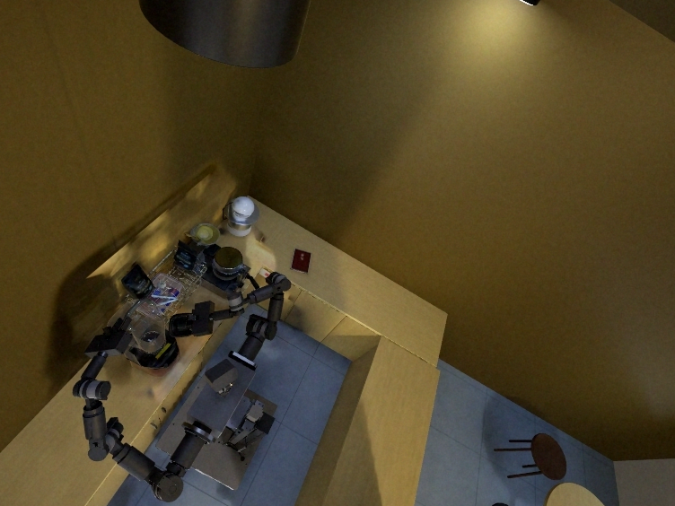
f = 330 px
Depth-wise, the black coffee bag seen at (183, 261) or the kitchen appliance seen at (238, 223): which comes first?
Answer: the black coffee bag
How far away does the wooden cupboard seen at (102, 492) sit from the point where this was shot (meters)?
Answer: 1.7 m
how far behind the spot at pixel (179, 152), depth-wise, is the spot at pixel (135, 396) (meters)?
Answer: 0.3 m
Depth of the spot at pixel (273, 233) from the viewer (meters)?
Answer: 2.7 m
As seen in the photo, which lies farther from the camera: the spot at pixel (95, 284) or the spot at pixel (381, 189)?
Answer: the spot at pixel (381, 189)
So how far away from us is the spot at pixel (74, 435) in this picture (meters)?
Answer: 1.6 m
